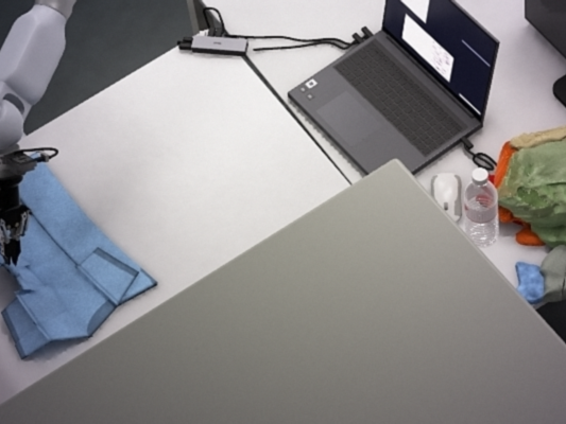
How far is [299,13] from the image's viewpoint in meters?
4.664

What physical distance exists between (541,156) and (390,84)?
41.1 centimetres

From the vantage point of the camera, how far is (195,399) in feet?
9.531

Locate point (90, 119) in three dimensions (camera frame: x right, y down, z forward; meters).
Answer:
(-0.400, -0.193, 4.558)

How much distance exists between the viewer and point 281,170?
4.439 meters

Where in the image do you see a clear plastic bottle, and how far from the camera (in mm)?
(475,226), 4227 mm

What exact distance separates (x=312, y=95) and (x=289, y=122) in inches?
2.93

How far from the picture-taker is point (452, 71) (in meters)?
4.436

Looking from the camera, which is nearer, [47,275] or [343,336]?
[343,336]

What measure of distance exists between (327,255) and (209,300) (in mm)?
174

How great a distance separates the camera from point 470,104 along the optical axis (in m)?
4.434

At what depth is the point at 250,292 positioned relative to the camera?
9.807 ft

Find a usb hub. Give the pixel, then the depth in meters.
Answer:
(215, 43), 4.611 meters

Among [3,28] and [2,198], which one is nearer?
[2,198]

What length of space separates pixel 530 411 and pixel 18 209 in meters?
1.640

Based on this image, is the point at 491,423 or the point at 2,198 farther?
the point at 2,198

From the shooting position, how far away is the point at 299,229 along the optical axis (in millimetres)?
3038

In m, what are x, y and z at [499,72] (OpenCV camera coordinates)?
(0.448, -0.289, 4.526)

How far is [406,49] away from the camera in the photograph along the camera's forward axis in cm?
454.7
